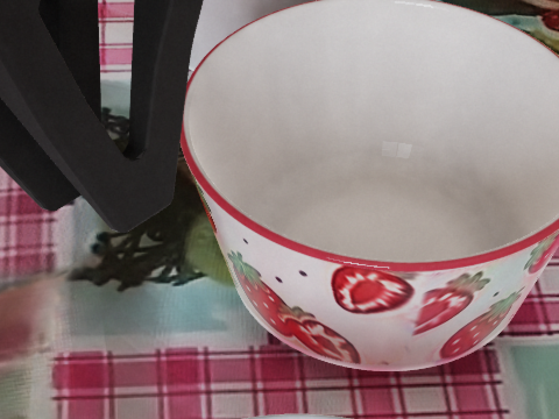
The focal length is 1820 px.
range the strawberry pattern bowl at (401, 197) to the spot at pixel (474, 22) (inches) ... 2
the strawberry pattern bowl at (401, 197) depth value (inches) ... 21
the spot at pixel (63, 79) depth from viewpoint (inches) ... 13
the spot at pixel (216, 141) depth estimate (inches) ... 20
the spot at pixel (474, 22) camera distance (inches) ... 21
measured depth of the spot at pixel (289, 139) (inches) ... 21
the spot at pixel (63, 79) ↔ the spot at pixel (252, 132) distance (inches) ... 8
